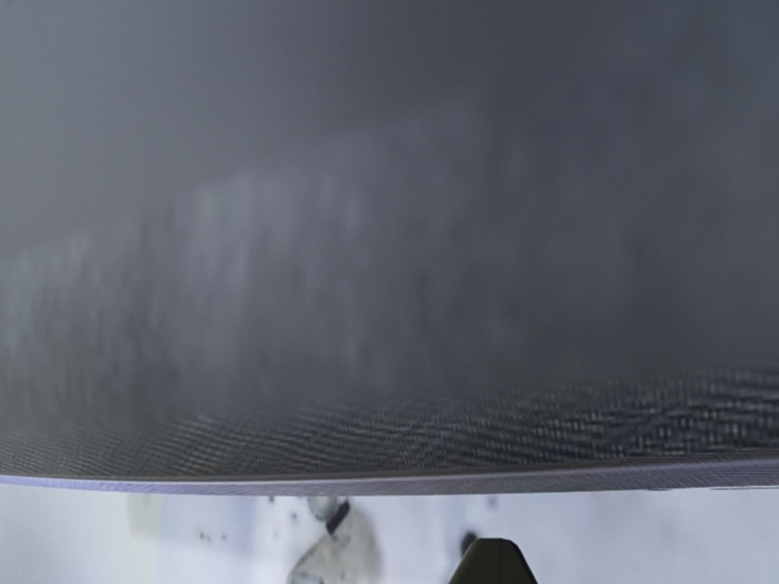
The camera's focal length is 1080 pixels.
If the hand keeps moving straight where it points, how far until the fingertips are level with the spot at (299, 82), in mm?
38
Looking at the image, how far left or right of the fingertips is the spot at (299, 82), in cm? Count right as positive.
-2.4
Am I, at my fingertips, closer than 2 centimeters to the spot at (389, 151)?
no
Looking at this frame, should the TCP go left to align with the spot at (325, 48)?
yes
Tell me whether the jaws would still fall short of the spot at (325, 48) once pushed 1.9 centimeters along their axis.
yes
